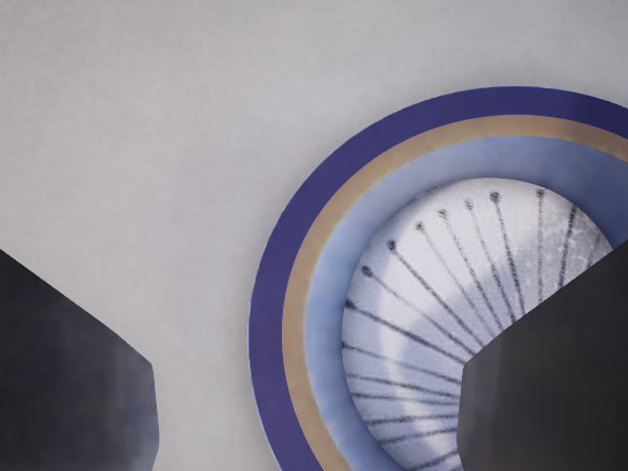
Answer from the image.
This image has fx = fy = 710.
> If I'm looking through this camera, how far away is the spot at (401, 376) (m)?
0.148 m
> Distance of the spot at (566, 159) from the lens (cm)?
14.3 cm
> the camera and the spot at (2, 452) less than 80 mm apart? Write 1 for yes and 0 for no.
1
